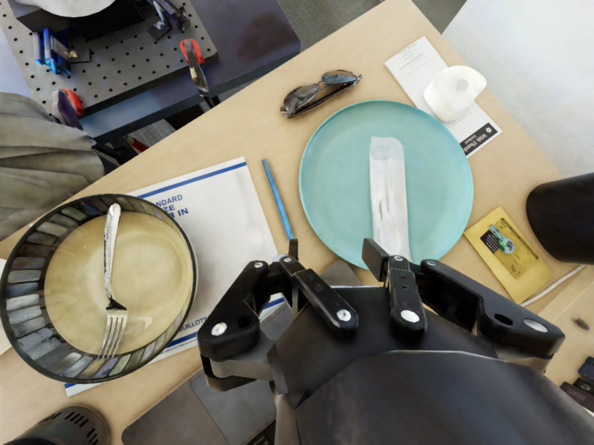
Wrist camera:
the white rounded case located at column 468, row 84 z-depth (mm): 279
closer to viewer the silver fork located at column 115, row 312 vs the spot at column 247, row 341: spot at column 247, row 341
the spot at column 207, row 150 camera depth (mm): 275
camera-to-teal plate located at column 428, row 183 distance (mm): 283
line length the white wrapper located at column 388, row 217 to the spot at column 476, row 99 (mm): 276
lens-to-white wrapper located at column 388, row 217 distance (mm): 259
